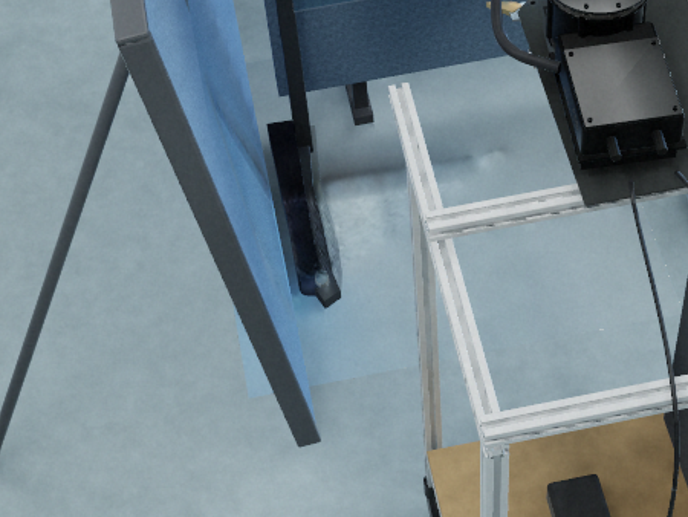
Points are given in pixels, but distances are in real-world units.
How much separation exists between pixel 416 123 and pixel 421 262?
0.163 metres

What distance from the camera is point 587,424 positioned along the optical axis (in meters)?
1.307

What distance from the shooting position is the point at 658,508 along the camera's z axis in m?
1.851

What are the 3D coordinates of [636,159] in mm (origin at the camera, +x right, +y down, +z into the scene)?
(259, -87, 1426)

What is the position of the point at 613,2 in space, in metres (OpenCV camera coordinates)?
(0.237, -0.225, 1.412)

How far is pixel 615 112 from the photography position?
1.381 metres

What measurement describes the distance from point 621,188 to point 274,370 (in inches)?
26.20

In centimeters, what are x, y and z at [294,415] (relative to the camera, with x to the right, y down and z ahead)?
(-6.2, 19.7, 205.4)

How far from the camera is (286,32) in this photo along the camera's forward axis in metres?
2.196

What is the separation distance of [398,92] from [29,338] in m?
0.612

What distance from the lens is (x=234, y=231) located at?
5.731 feet

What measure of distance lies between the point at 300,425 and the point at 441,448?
0.235 metres

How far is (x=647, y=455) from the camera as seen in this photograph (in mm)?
1891

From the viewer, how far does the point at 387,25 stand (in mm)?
2268

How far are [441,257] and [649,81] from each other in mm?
237

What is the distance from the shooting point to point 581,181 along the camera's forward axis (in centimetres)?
142.5

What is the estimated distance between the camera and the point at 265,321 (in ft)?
6.154
